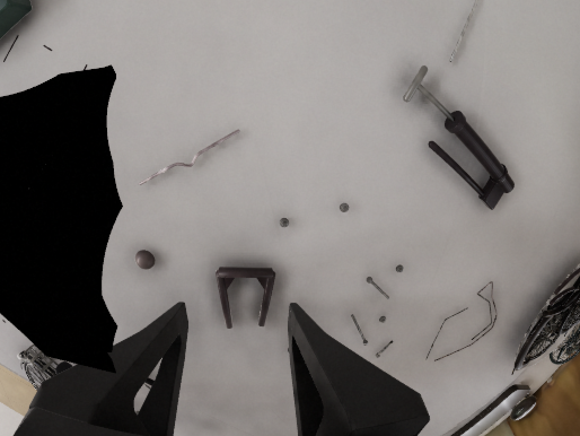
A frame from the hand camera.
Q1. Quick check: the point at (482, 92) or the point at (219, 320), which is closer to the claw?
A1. The point at (219, 320).

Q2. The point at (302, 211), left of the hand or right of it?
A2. Right.

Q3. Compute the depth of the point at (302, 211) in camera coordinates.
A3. 123 millimetres.

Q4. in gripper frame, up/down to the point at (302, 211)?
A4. Up by 41 millimetres.

